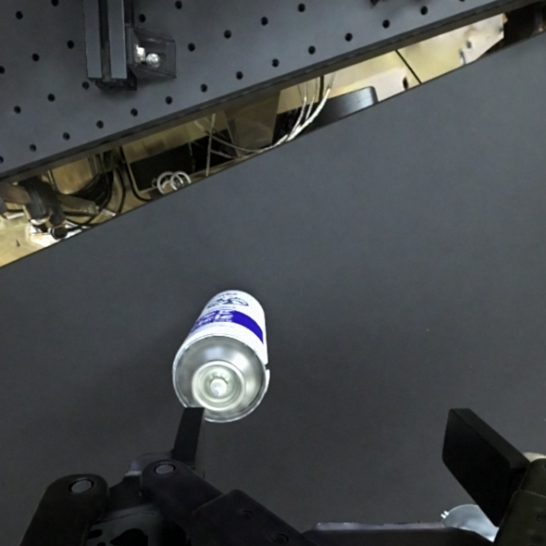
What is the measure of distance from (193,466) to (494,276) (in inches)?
15.70

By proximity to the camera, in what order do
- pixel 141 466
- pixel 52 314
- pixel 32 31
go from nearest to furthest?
pixel 141 466 < pixel 32 31 < pixel 52 314

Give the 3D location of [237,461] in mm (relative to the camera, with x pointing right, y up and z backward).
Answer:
(-38, -201, -446)

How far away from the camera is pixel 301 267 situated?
0.428 m

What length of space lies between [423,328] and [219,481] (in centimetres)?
26.3

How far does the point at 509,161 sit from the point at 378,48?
149 millimetres

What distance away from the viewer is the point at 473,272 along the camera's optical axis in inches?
17.10

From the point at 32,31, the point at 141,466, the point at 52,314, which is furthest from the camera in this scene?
the point at 52,314

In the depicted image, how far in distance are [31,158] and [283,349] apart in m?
0.276

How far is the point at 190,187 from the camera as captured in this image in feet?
1.369

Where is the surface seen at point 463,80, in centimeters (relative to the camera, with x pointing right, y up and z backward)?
(15.8, 15.5, -41.7)

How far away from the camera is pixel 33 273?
41.9 centimetres

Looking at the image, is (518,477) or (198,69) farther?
(198,69)

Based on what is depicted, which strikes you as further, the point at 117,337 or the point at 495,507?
the point at 117,337

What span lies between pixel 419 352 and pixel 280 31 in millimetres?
303

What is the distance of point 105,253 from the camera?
0.420 m

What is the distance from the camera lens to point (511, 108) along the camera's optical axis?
1.381 ft

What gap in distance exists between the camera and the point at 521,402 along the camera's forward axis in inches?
17.71

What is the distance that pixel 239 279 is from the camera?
427 mm

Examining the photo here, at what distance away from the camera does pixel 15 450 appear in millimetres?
437

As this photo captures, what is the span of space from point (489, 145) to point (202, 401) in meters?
0.338

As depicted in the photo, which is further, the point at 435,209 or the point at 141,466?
the point at 435,209

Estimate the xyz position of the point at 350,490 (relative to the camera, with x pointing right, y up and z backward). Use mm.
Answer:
(83, -235, -454)
